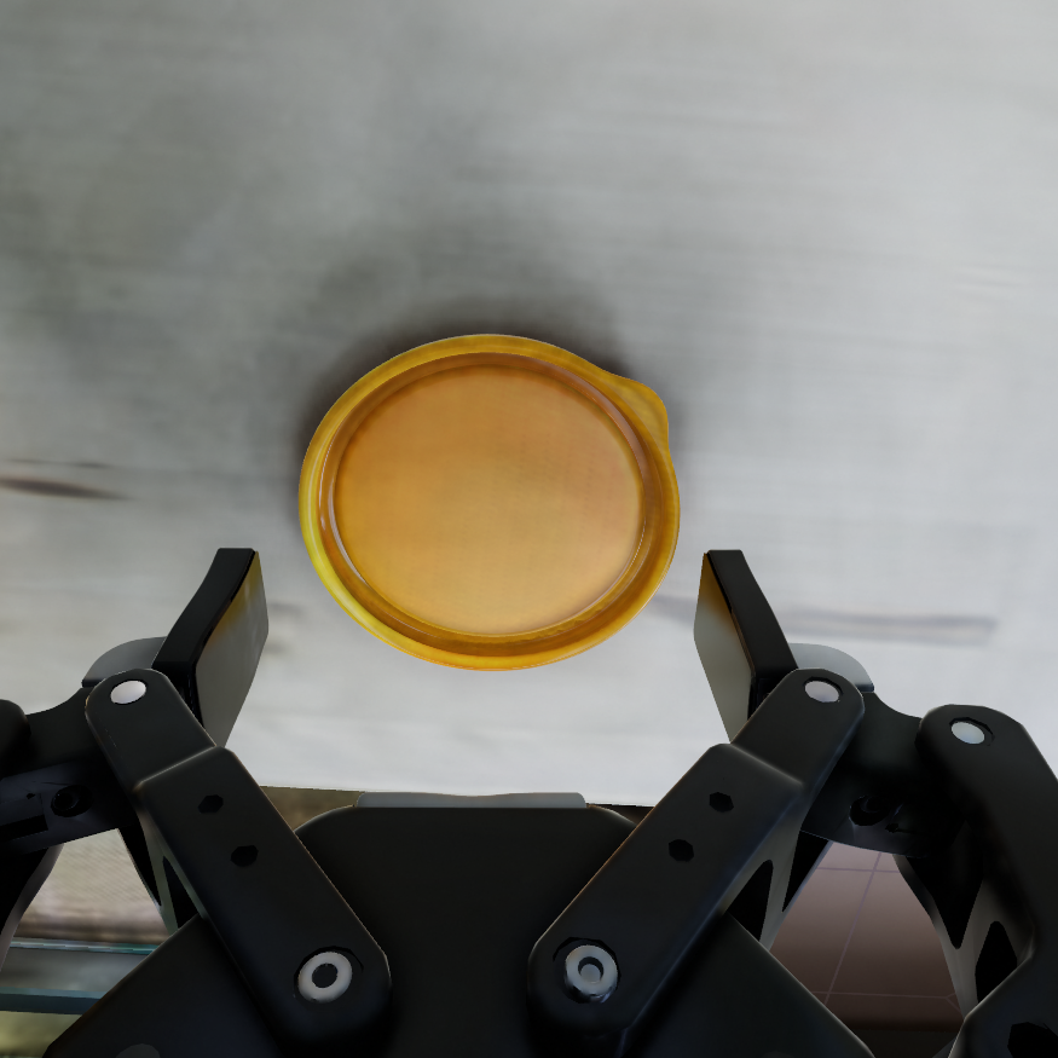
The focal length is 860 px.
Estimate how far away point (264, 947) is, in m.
0.087
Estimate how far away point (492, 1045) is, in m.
0.082
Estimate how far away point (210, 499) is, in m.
0.185
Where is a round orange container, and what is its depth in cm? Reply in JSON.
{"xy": [461, 490], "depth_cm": 17.9}
